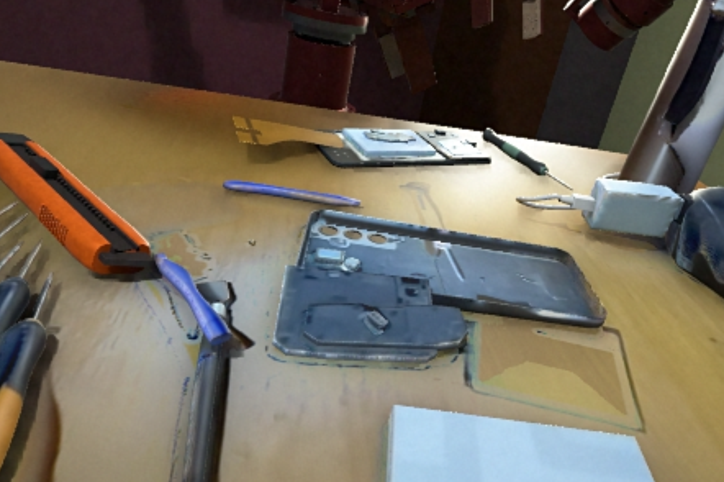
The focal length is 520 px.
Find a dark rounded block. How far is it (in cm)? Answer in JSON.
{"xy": [710, 238], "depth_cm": 35.7}
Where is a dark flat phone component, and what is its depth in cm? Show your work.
Location: (351, 331)
Opposite edges: (304, 325), (468, 328)
Apparent size = √((468 - 304)² + (328 - 325)²) = 164 px
Actual size ≈ 7.6 cm
Distance from the camera = focal length × actual size / apparent size = 520 × 7.6 / 164 = 24.1 cm
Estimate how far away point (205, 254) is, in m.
0.275
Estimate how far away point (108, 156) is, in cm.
35.3
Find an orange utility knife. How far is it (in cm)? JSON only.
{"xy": [77, 207], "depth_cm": 26.3}
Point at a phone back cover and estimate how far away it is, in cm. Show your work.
Location: (436, 253)
Opposite edges: (301, 244), (596, 293)
Apparent size = √((596 - 301)² + (293 - 244)²) = 299 px
Actual size ≈ 17.7 cm
Distance from the camera = focal length × actual size / apparent size = 520 × 17.7 / 299 = 30.8 cm
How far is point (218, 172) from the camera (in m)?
0.366
